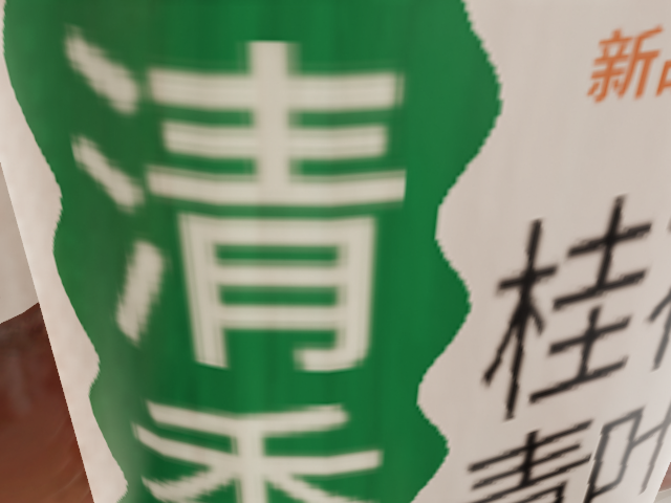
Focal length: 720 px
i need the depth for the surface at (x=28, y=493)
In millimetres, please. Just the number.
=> 195
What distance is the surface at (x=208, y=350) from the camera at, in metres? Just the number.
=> 0.039
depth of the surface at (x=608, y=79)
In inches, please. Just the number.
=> 1.3
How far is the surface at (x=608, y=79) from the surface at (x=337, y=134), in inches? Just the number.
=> 0.5
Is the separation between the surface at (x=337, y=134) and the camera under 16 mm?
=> nope
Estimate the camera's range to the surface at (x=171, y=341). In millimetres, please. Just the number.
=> 39
